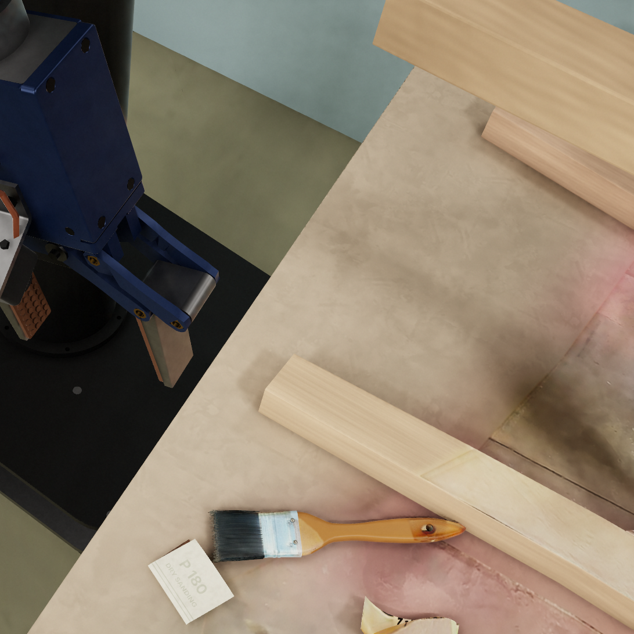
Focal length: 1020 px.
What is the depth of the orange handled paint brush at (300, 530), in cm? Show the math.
Physical size ≈ 19.6 cm
Endpoints: (212, 536), (451, 521)
Size in the image = √((451 - 212)² + (536 - 521)²) = 239 px
Distance from the camera = focal length · physical size / size in the image = 1020 · 19.6 / 239 = 83.6 cm
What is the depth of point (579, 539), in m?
0.805
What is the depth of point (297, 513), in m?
0.810
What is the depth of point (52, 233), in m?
0.410
